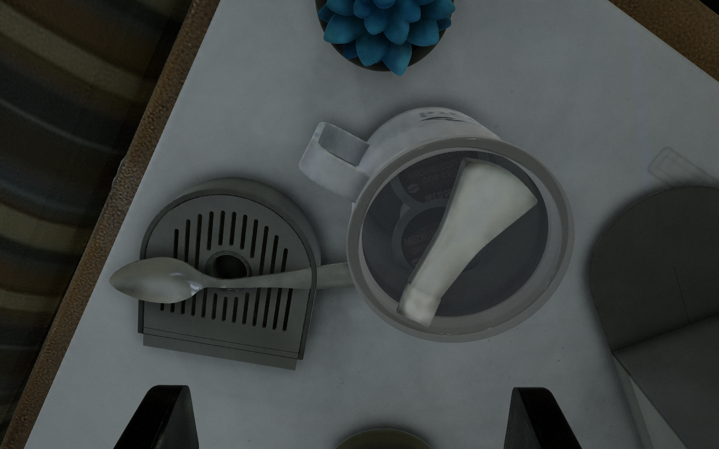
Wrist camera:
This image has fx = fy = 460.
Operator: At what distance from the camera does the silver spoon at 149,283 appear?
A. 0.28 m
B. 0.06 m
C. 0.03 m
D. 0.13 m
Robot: A
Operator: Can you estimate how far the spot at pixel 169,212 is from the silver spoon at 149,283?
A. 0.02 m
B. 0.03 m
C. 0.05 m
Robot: C
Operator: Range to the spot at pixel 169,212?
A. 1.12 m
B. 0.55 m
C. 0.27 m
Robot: C
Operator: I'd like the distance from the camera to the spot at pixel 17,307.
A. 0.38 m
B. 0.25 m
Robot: A
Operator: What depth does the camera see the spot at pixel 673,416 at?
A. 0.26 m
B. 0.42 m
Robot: A
